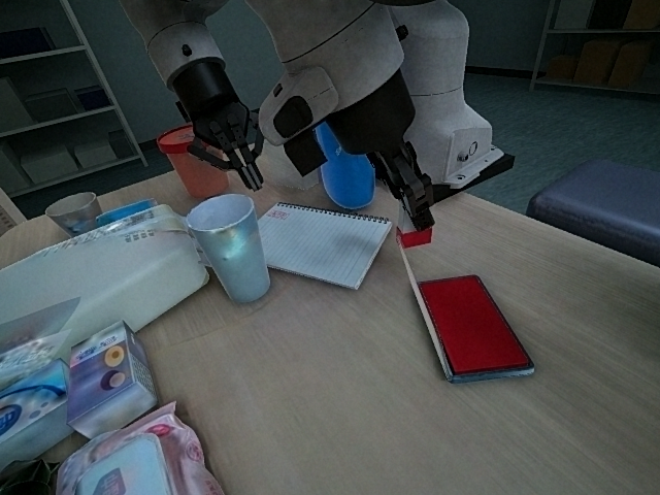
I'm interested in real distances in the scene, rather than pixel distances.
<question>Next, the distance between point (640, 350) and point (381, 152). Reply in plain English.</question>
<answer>distance from point (640, 350) to point (381, 152) is roughly 0.300 m</answer>
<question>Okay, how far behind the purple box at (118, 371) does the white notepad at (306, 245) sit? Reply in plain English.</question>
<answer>Depth-wise, the white notepad at (306, 245) exceeds the purple box at (118, 371) by 0.173 m.</answer>
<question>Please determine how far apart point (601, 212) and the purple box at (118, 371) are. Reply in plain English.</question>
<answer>The straight-line distance between point (601, 212) and the purple box at (118, 371) is 0.630 m.</answer>
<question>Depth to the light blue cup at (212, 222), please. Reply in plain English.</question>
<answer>The light blue cup at (212, 222) appears at a camera distance of 0.393 m.</answer>
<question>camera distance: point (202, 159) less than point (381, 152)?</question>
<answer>No.</answer>
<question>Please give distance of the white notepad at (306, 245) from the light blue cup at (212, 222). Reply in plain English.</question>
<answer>Going straight from the white notepad at (306, 245) to the light blue cup at (212, 222) covers 0.135 m.</answer>
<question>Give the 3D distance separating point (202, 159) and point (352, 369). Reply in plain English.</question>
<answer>The distance of point (202, 159) from point (352, 369) is about 0.341 m.</answer>
